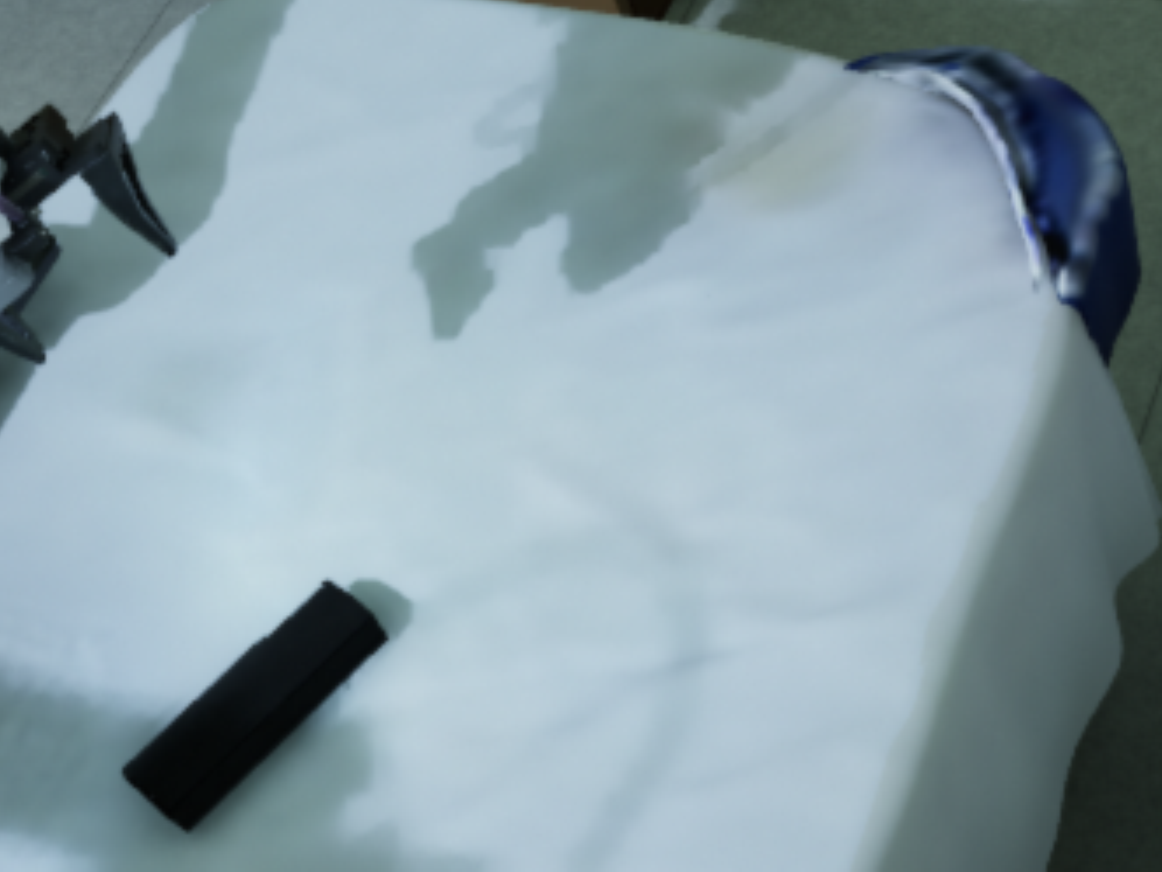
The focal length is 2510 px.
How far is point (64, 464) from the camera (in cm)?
163.9
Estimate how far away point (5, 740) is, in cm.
150.6
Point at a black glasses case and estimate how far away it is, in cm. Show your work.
Location: (187, 796)
Opposite edges: (151, 805), (360, 602)
Size in pixels = √((360 - 151)² + (805 - 602)²) = 291 px
True size ≈ 16.1 cm
Distance from the camera = focal length × true size / size in pixels = 2510 × 16.1 / 291 = 138.9 cm
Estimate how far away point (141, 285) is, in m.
1.728
